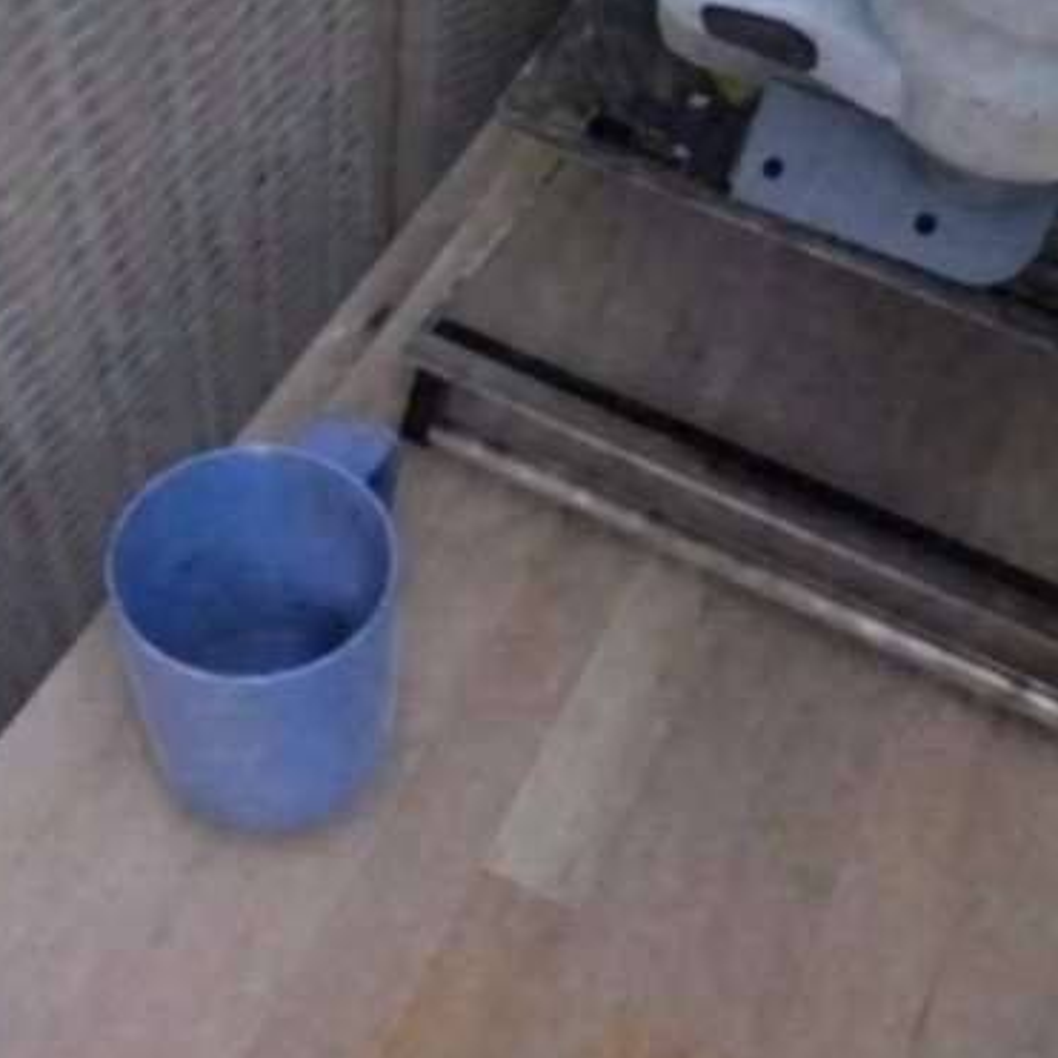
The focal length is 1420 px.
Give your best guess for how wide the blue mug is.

Approx. 77 millimeters.

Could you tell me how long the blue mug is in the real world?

Approx. 120 millimeters.

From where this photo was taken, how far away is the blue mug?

Approx. 379 millimeters.

